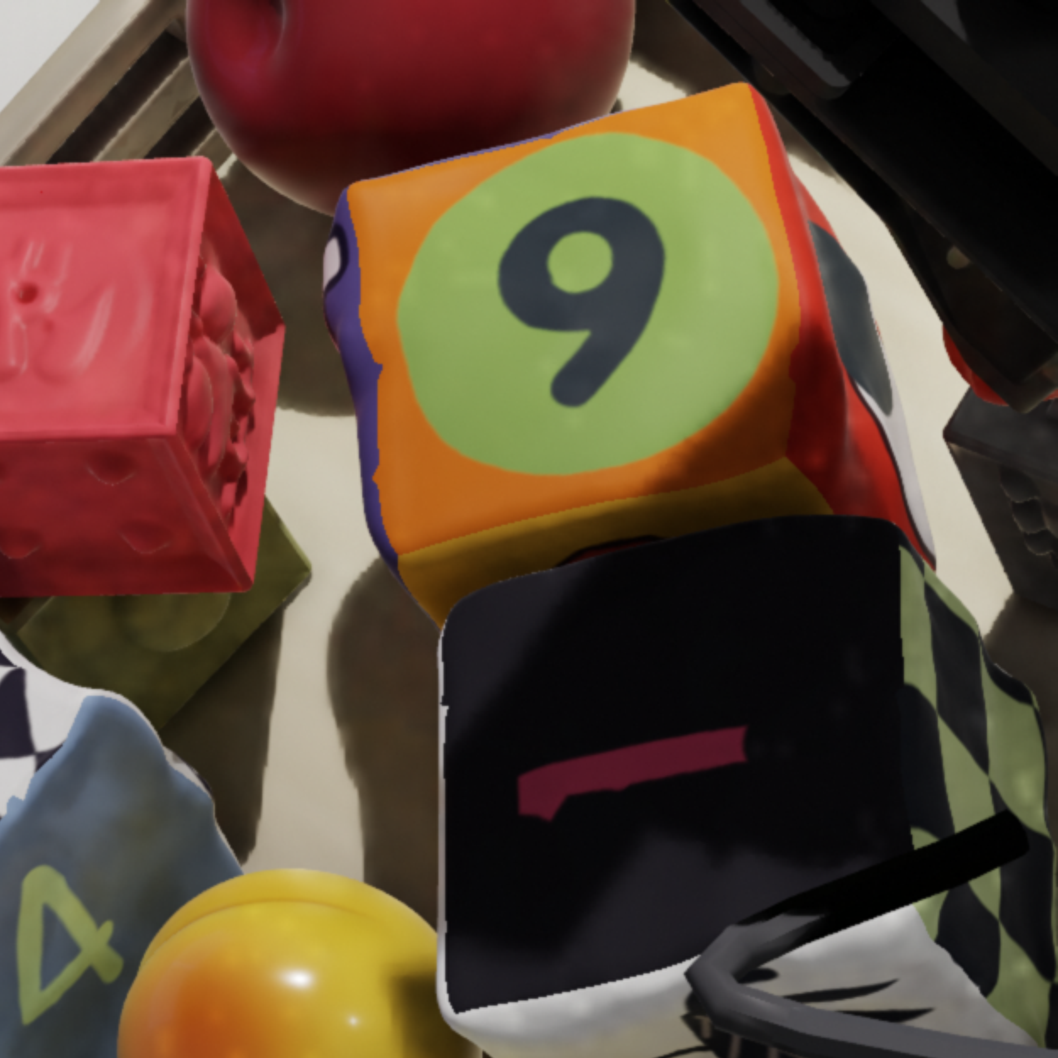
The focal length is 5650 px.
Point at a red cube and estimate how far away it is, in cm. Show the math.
Pixel: (82, 380)
Endpoints: (68, 164), (77, 595)
Size in the image = √((77 − 68)² + (595 − 164)²) = 431 px
True size ≈ 7.4 cm
Depth = focal length × true size ÷ size in the image = 5650 × 7.4 ÷ 431 = 97.0 cm
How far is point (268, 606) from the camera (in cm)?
101.1
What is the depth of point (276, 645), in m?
1.010
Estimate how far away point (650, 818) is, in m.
0.871
